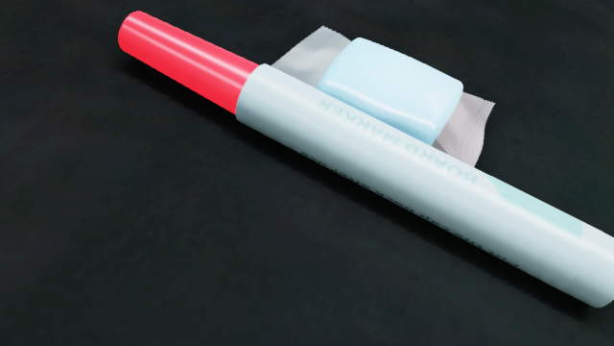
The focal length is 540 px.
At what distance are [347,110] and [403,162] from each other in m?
0.020

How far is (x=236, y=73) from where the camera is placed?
14.3cm

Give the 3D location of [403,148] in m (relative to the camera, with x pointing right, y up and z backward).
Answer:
(0.024, 0.006, -0.134)

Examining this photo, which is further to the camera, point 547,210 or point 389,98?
point 389,98

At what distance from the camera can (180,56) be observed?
14.6 cm

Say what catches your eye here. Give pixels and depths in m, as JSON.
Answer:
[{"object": "marker", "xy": [331, 135], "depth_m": 0.136}]

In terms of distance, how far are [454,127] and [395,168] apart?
0.124ft

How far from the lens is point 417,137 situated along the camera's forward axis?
0.501 ft

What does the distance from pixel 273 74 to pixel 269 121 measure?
13 mm

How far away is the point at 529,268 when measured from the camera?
0.130m

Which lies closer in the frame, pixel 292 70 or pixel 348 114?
pixel 348 114

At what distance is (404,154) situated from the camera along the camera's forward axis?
133 millimetres

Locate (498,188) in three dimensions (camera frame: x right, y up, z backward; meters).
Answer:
(0.047, -0.004, -0.131)

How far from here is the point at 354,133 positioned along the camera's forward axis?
0.135m

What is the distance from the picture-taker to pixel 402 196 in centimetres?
13.5

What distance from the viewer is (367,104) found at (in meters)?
0.153
